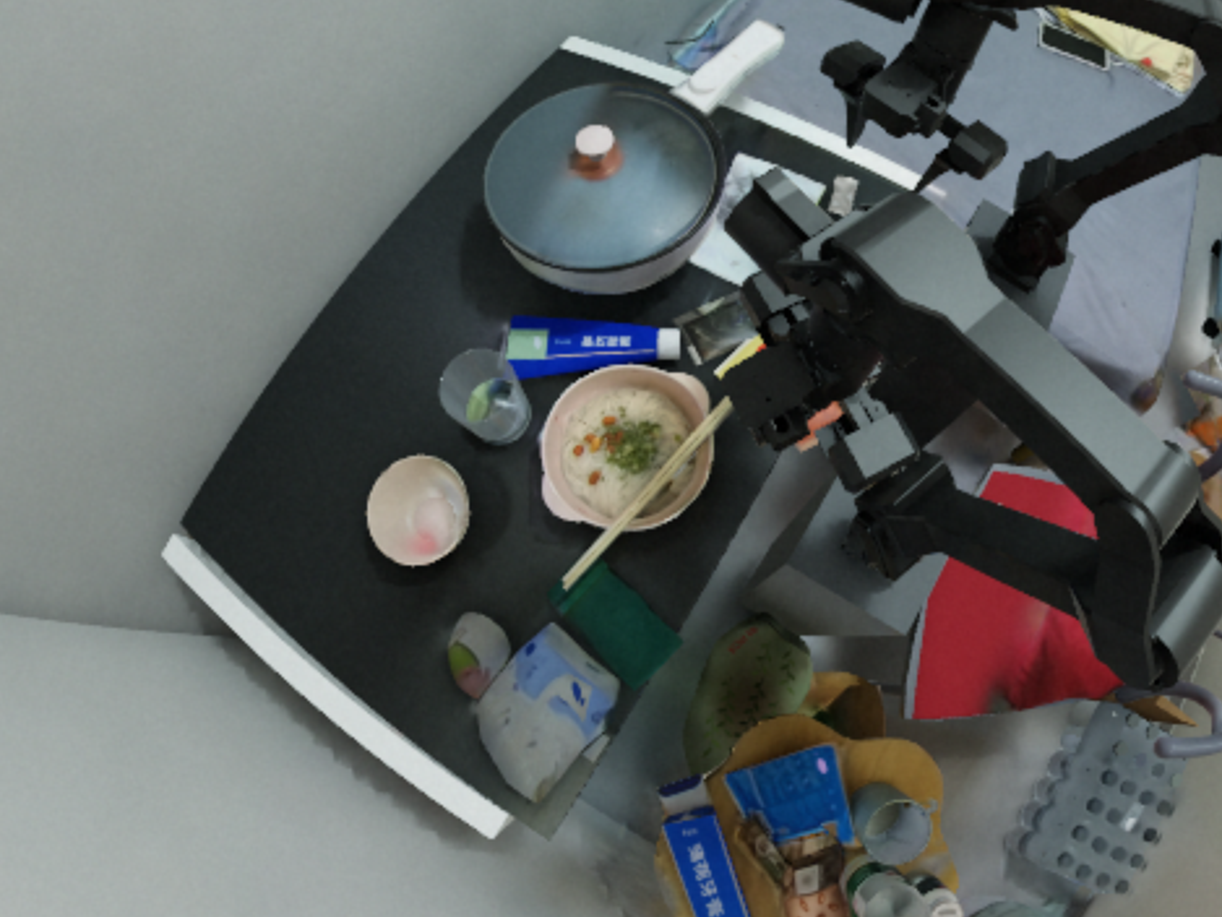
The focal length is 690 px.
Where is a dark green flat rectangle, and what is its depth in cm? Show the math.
Position in the image: (639, 629)
Endpoints: (586, 644), (638, 592)
Size in pixels = sqrt((638 - 586)^2 + (644 - 592)^2) = 74 px
Actual size: about 7.0 cm
Distance = focal length * actual size / size in pixels = 690 * 7.0 / 74 = 65.3 cm
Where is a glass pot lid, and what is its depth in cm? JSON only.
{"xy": [655, 170], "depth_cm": 62.9}
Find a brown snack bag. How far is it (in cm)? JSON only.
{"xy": [801, 884], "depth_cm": 66.9}
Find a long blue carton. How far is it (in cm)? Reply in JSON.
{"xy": [707, 853], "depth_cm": 66.3}
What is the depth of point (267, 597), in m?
0.648
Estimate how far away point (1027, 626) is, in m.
0.911
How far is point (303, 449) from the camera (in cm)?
69.5
